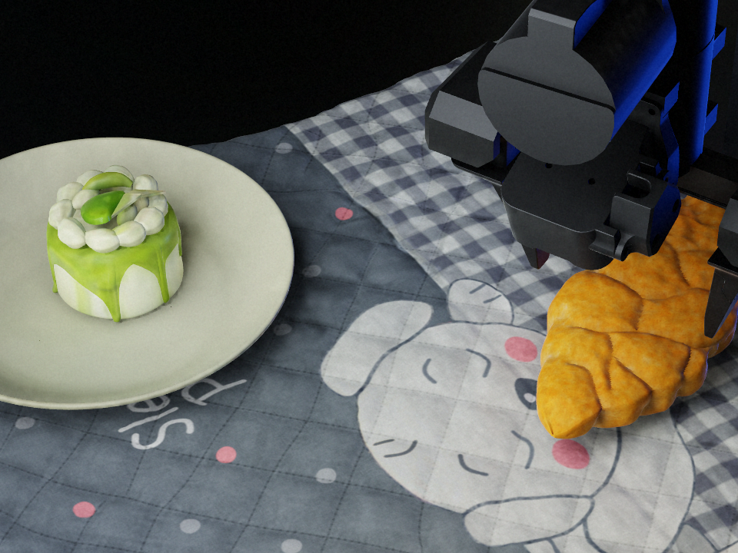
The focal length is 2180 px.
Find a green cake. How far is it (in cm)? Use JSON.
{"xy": [101, 259], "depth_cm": 105.3}
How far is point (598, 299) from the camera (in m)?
1.035
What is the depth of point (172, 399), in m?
1.043
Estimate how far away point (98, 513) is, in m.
0.989
